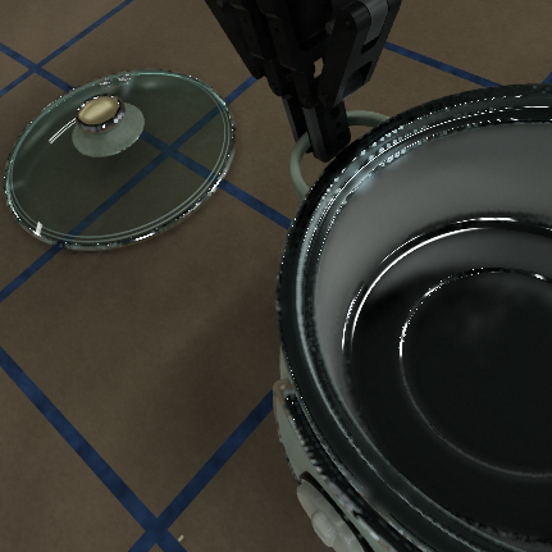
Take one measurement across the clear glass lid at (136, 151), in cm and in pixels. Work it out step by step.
Real size ≈ 23.7 cm
Edges: (11, 214), (228, 105)
Size in pixels = sqrt((228 - 11)^2 + (214 - 105)^2) = 243 px
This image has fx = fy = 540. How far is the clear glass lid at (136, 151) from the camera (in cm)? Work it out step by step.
Depth = focal length * real size / size in pixels = 540 * 23.7 / 243 = 52.7 cm
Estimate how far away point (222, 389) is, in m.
0.397
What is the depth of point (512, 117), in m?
0.279
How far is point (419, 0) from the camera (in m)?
0.600
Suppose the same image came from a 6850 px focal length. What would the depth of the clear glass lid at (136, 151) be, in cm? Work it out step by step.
Depth = focal length * real size / size in pixels = 6850 * 23.7 / 243 = 668.1 cm
